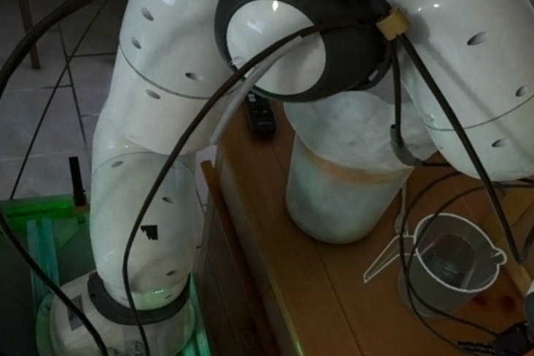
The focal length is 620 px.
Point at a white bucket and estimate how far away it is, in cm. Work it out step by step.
Location: (311, 191)
Endpoints: (287, 180), (386, 209)
Apparent size = sqrt((386 - 287)**2 + (209 - 180)**2) = 103 px
Real size ~ 16.0 cm
Depth = focal length * real size / apparent size = 620 * 16.0 / 103 = 96.3 cm
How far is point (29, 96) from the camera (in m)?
2.166
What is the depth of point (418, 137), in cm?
77.1
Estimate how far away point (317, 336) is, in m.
0.897
